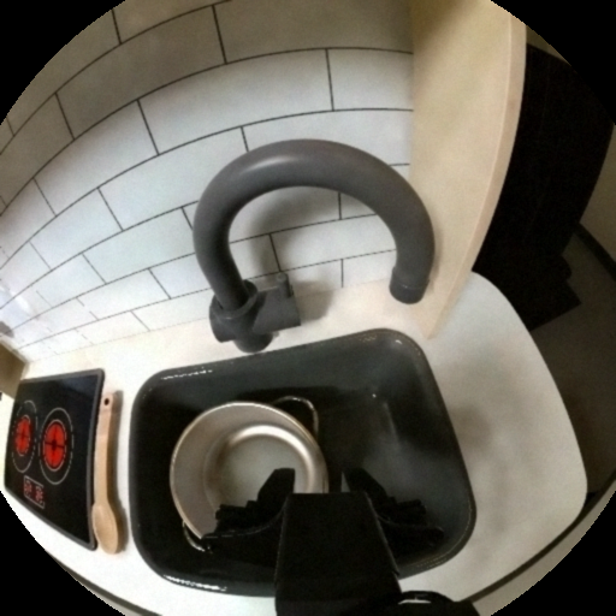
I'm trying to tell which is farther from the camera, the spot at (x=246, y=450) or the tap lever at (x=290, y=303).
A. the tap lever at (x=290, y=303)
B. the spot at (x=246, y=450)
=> B
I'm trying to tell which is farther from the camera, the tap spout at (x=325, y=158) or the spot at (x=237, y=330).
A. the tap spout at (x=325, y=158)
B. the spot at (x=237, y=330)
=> B
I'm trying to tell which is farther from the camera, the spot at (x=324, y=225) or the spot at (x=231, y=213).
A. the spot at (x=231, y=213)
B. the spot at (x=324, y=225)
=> B
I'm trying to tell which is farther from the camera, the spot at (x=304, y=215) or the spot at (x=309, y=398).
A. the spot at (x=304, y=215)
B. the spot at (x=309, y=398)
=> B
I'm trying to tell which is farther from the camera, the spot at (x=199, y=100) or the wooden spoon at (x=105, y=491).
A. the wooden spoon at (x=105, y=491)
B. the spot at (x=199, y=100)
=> A
